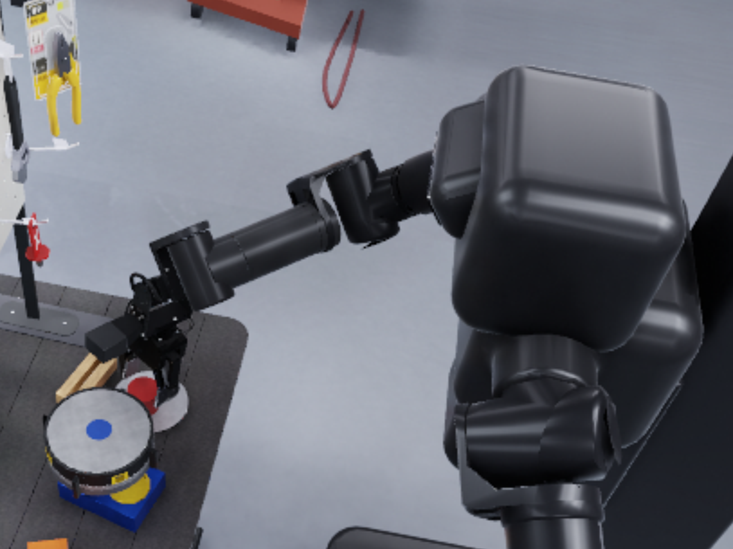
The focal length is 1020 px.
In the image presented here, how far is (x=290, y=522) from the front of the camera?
2.268 m

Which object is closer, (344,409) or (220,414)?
(220,414)

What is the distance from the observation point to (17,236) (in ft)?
5.126

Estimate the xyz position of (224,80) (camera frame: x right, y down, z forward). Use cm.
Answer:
(-47.3, -64.0, 338.6)

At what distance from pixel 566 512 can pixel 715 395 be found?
316 mm

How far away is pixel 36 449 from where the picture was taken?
152.1 centimetres

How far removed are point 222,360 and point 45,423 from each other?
0.386m

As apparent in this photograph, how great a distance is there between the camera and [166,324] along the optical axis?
4.866 ft

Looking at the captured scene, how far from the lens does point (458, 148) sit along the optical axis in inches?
39.67

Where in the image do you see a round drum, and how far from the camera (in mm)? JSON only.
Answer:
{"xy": [112, 497], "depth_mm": 1434}

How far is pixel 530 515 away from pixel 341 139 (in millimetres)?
2455

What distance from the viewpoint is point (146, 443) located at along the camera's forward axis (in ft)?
4.526

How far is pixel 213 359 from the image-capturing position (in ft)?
5.569

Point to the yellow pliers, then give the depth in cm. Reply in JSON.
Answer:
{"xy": [49, 49], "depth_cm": 128.0}

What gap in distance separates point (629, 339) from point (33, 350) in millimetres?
1038

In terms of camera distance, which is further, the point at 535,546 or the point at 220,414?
the point at 220,414

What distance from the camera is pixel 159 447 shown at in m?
1.558

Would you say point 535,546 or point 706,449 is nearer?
point 535,546

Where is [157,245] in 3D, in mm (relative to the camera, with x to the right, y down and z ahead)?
(-289, -40, 1395)
